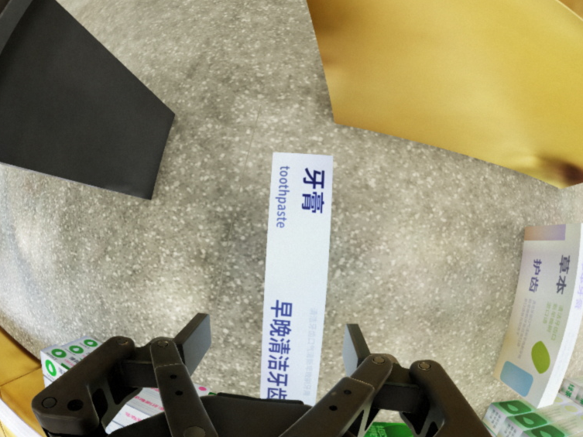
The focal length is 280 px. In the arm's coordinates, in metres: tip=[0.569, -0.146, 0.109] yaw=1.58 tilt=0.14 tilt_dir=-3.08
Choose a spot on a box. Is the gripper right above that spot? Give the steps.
Box: pixel (288, 327)
Where the gripper would land: (285, 304)
Error right in the image ≈ 0.004 m
Error up in the image ≈ -0.019 m
Image right, in the arm's axes = (cos(yaw), sin(yaw)) = (cos(1.58), sin(1.58)) = (-0.009, 1.000)
Image up, in the arm's axes = (-sin(yaw), cos(yaw)) = (-1.000, -0.009)
Move = error right × image right + error up × image up = 0.004 × (-0.009, 1.000) + (-0.019) × (-1.000, -0.009) = (0.019, 0.004) m
Target = tip + move = (0.569, -0.146) + (0.019, 0.004) = (0.588, -0.142) m
Length of the move = √(0.019² + 0.004²) = 0.019 m
Lined up (within 0.02 m)? 0.019 < 0.02, so yes
